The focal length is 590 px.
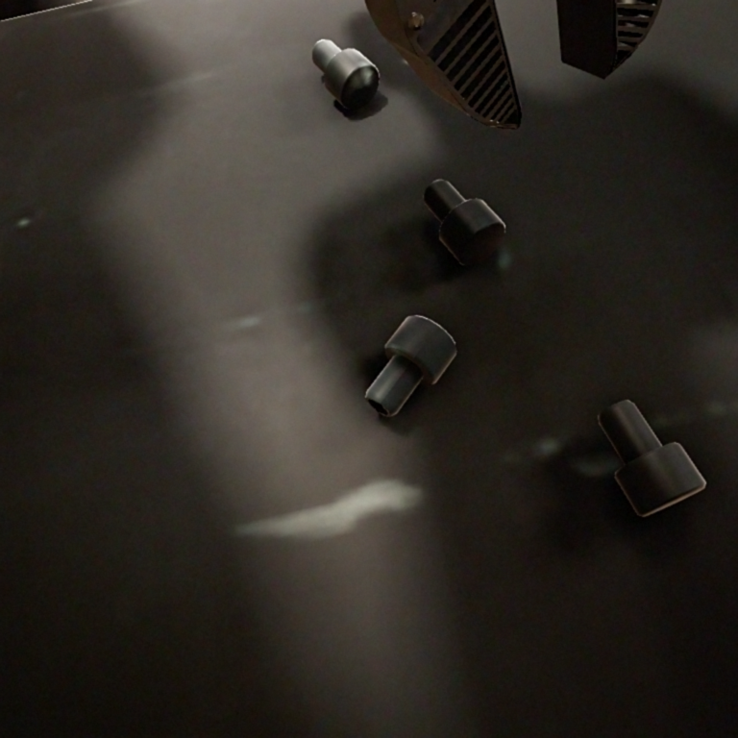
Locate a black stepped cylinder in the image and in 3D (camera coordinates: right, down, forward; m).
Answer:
[474,239], at (0.036, -0.044, 0.203)

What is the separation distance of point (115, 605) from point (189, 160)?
178mm

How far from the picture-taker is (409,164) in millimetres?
242

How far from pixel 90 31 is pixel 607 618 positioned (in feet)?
1.129

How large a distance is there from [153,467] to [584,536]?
0.455ft

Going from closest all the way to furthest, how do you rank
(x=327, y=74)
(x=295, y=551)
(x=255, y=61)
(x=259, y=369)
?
(x=295, y=551)
(x=259, y=369)
(x=327, y=74)
(x=255, y=61)

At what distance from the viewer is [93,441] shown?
204mm

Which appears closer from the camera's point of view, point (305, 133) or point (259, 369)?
point (259, 369)

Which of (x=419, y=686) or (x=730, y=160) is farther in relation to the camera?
(x=730, y=160)

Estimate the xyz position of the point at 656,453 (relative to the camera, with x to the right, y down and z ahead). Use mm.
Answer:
(79, 23, 163)

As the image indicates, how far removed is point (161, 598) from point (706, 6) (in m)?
0.325

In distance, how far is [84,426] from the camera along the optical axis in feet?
0.680

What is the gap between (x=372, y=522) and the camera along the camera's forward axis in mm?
184

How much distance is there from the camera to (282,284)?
0.224 metres

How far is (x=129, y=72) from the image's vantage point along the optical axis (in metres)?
0.283

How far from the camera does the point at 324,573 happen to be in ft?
0.587

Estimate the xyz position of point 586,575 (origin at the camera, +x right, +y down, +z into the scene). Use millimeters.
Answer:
(63, 60, 172)

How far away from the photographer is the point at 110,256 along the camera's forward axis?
0.780 feet
